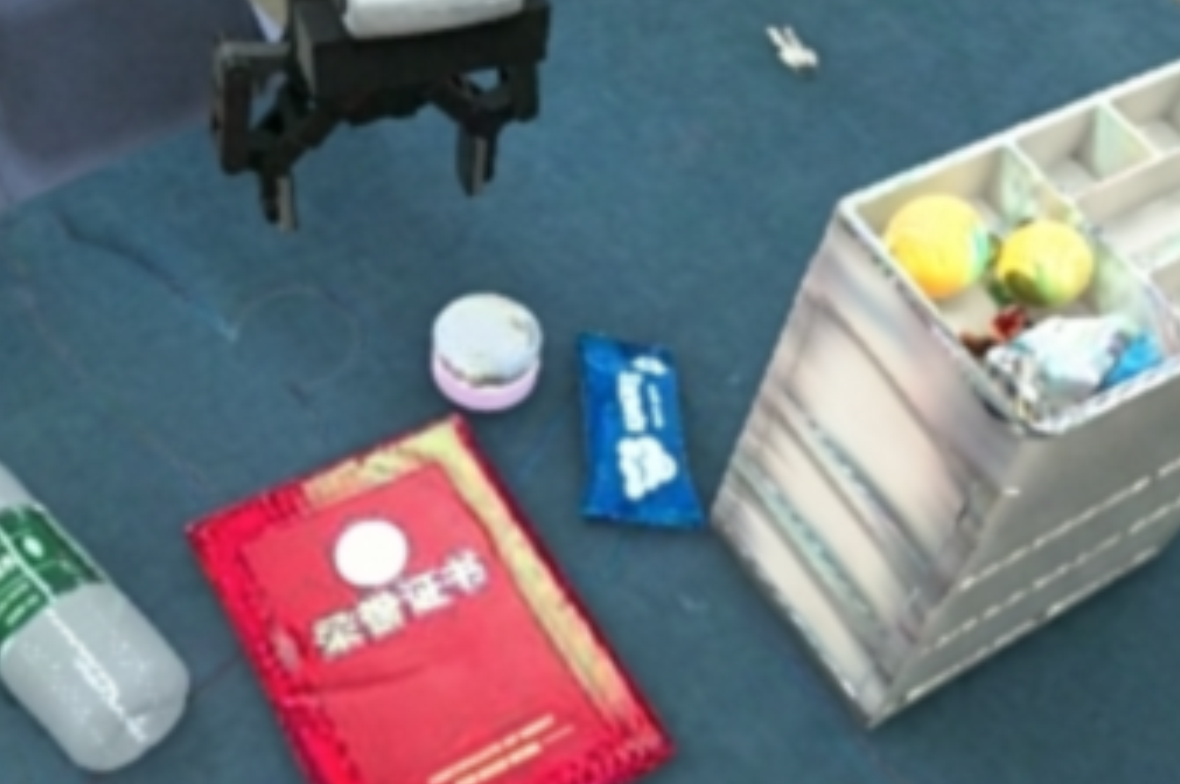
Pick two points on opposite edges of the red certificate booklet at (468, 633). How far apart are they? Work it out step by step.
Physical size ~ 15.8 cm
Edge pixels: (283, 727), (570, 583)
Apparent size = sqrt((570 - 283)**2 + (727 - 583)**2) = 321 px
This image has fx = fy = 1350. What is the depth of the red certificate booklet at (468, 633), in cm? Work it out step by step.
Depth = focal length * physical size / apparent size = 1350 * 15.8 / 321 = 66.4 cm
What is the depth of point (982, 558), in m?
0.542
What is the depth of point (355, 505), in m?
0.705
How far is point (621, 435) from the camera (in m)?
0.733
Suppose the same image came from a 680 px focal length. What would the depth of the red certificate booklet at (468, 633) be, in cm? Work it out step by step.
Depth = focal length * physical size / apparent size = 680 * 15.8 / 321 = 33.5 cm
